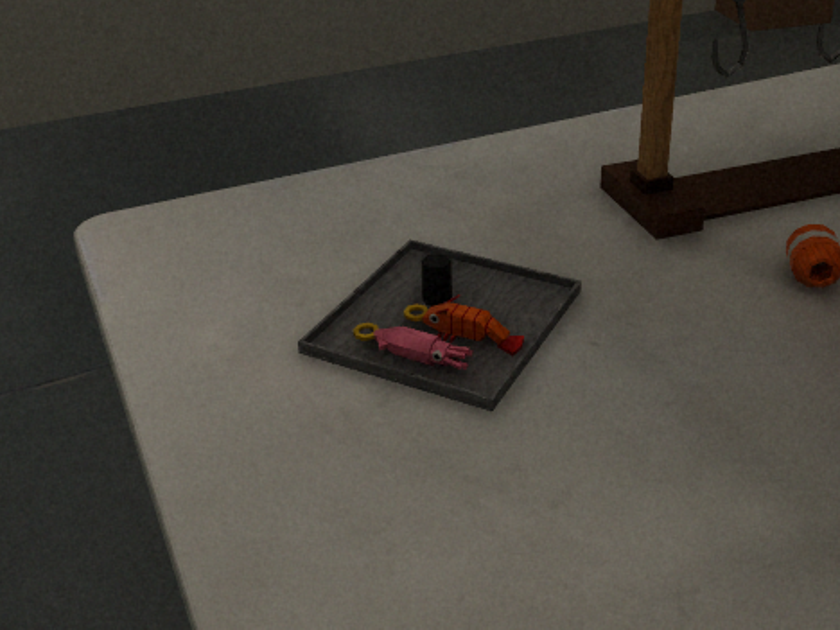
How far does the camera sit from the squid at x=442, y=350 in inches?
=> I'd estimate 22.2 inches.
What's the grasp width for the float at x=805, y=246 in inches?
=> 1.3 inches
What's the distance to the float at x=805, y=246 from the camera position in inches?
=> About 25.1 inches from the camera.
